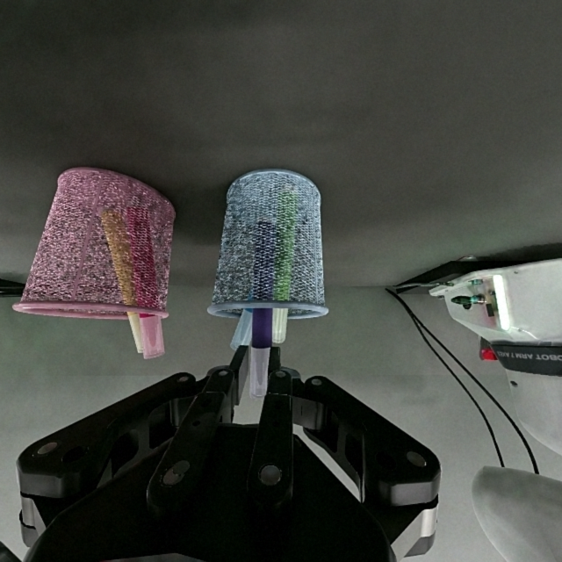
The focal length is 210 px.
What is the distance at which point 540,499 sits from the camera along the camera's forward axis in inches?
10.51

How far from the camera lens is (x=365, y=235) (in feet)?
0.841

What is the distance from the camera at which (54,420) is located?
1.481ft

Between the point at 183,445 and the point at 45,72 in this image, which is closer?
the point at 183,445

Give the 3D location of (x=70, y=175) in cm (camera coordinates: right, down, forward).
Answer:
(-14.8, -7.5, 15.2)

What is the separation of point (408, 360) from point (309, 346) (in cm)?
22.7

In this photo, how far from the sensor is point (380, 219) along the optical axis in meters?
0.220

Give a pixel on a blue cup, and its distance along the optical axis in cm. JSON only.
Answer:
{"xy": [306, 186], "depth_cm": 16.7}

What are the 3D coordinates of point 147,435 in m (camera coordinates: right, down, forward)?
(-0.056, 0.065, 0.091)

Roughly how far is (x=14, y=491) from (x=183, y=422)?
0.699 m

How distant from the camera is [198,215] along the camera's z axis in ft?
0.700

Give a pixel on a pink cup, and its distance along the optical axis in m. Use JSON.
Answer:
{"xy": [99, 185], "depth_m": 0.150}

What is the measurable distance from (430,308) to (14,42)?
0.660m

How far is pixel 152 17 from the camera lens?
0.081 meters

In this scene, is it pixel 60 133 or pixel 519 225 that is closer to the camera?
pixel 60 133

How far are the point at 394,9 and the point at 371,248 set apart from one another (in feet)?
0.772

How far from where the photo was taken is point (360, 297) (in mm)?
525

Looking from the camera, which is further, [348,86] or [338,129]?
[338,129]

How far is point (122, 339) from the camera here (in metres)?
0.493
